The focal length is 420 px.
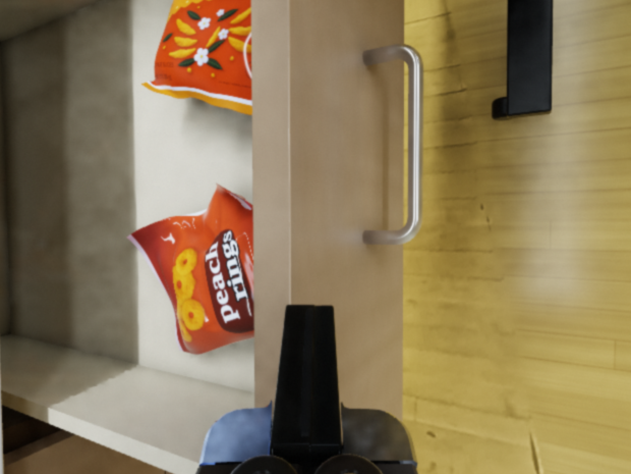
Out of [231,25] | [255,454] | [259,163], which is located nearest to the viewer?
[255,454]

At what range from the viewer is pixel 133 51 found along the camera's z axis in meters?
0.39

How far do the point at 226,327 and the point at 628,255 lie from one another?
31.96 inches

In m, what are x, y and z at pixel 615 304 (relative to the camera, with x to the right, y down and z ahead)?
(0.573, 0.129, 0.790)

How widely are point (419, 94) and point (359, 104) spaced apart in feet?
0.11

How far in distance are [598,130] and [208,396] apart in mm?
849

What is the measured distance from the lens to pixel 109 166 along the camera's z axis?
41.2 centimetres

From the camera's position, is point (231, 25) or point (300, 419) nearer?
point (300, 419)

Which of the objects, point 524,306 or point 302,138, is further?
point 524,306

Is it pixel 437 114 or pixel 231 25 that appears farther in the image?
pixel 437 114

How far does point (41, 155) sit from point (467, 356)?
0.87m

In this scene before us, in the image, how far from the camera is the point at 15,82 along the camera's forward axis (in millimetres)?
489

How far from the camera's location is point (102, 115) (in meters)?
0.41

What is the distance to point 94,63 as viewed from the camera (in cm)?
41.8

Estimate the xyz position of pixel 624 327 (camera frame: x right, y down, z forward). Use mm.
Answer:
(587, 172, 784)

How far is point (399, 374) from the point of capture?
300mm

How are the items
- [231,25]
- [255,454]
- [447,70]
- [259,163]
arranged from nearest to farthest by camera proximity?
[255,454] < [259,163] < [231,25] < [447,70]

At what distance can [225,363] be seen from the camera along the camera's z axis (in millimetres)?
347

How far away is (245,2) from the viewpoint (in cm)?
27.6

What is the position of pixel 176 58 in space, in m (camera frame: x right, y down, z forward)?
(-0.098, -0.125, 0.294)

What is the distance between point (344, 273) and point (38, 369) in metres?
0.34

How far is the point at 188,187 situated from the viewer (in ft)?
1.18

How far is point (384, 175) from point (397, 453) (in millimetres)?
212
